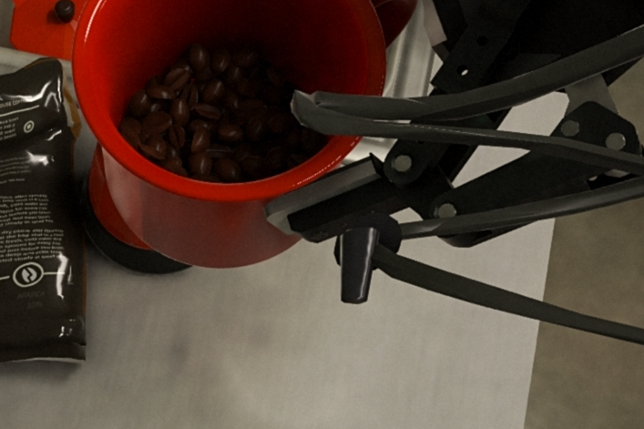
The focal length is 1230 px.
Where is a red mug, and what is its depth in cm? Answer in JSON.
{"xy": [162, 88], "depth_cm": 41.5}
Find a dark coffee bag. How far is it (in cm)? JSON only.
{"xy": [25, 106], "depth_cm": 91.7}
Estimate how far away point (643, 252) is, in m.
1.89
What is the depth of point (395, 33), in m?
0.41
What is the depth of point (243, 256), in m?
0.40
